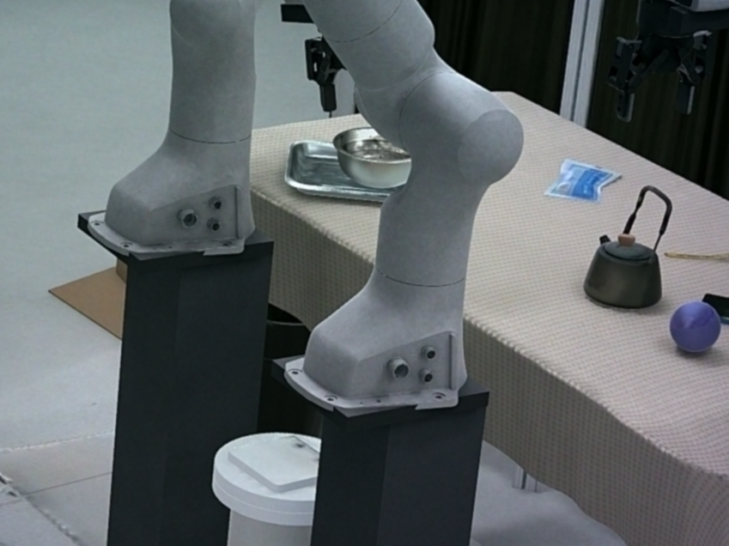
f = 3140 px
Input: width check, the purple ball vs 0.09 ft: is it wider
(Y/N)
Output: Y
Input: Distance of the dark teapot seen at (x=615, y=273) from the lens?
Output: 13.3 ft
